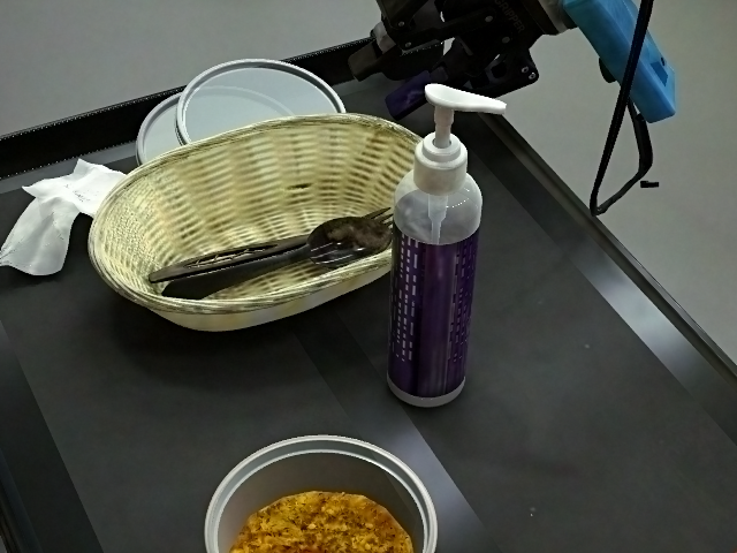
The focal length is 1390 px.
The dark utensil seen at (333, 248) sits 89.5 cm from the camera.
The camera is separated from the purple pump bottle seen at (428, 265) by 73.5 cm.
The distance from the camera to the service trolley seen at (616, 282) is 89.6 cm.
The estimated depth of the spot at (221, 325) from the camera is 83.3 cm.
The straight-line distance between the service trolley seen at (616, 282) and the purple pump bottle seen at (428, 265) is 20.6 cm.
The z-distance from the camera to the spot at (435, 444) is 79.6 cm.
